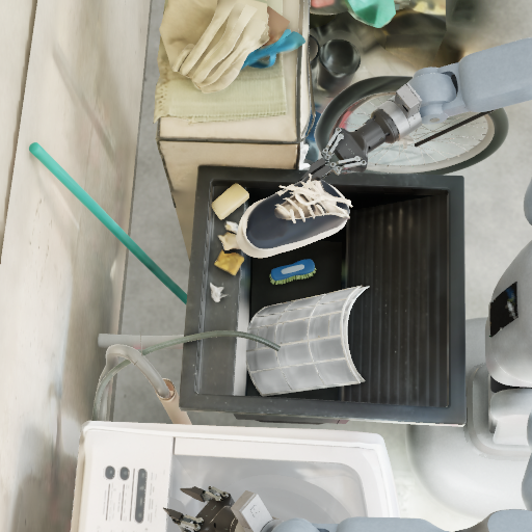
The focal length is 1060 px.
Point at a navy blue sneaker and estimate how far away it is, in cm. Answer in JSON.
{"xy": [266, 232], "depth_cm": 184.3}
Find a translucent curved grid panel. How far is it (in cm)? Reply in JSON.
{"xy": [301, 348], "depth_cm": 241.2}
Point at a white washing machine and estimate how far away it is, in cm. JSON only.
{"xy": [139, 485], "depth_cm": 202.6}
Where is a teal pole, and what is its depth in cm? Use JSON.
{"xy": [109, 224], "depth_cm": 236.7}
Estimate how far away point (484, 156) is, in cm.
317.1
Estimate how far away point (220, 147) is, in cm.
234.0
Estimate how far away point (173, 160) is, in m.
2.421
